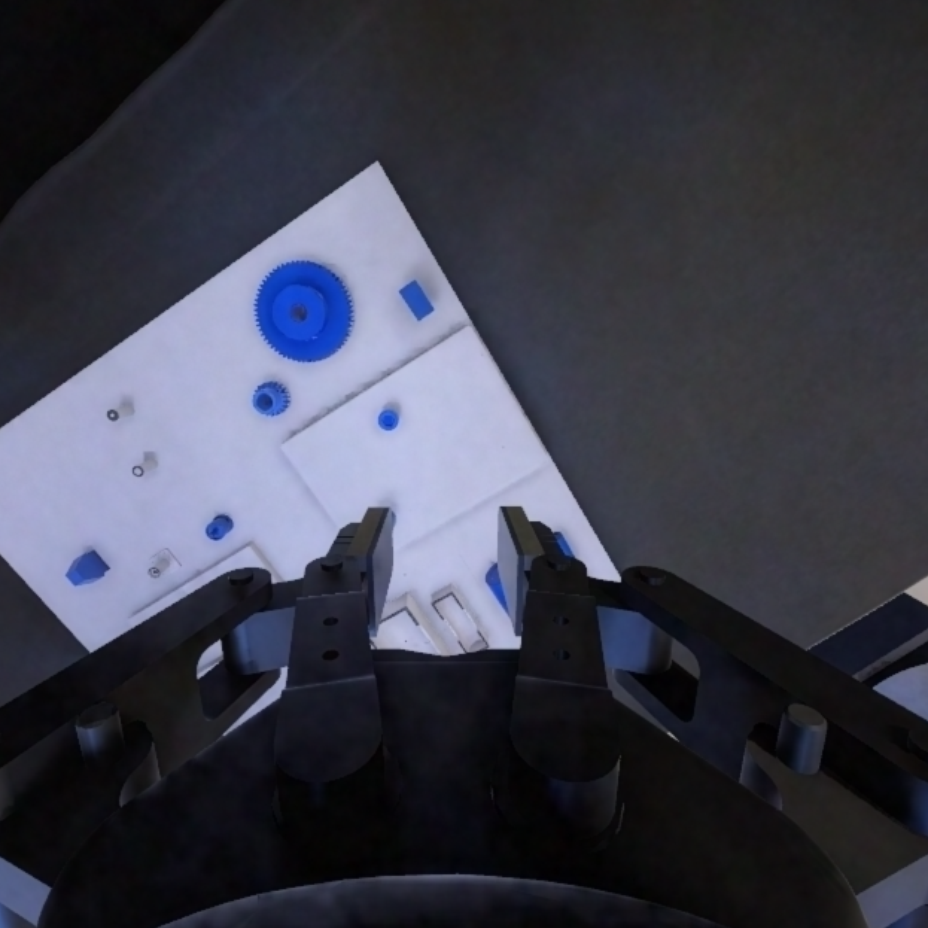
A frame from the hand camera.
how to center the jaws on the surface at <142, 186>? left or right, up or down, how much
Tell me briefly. You'd go 7.5 inches to the left and 5.8 inches up.
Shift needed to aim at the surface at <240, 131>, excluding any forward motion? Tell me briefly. Translate 4.9 inches to the left and 7.0 inches up.
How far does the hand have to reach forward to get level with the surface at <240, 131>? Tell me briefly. 8.2 inches forward.
